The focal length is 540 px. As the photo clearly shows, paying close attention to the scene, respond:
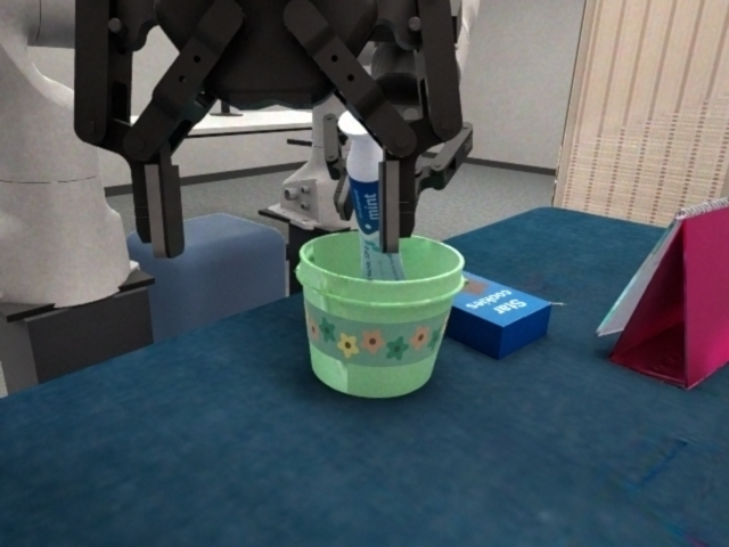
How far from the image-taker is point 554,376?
520 mm

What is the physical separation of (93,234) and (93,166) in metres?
0.078

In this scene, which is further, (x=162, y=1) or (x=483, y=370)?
(x=483, y=370)

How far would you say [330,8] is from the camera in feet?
0.660

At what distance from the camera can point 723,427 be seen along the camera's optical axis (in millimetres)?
452

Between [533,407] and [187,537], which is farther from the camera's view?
[533,407]

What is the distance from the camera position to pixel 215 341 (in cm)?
55.9

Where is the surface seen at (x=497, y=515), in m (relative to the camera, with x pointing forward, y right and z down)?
(0.351, 0.086, 0.157)

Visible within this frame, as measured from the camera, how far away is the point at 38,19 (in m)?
0.544

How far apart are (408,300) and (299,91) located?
24.6 centimetres

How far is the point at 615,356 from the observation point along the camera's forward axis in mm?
563

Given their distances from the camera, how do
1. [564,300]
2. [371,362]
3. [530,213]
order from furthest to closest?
1. [530,213]
2. [564,300]
3. [371,362]

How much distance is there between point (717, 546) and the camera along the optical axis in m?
0.335

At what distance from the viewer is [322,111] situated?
3.031ft

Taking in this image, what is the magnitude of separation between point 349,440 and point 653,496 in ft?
0.713

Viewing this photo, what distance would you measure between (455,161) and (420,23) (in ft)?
0.827

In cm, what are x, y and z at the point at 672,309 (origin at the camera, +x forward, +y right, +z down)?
(60.2, 34.3, 4.0)
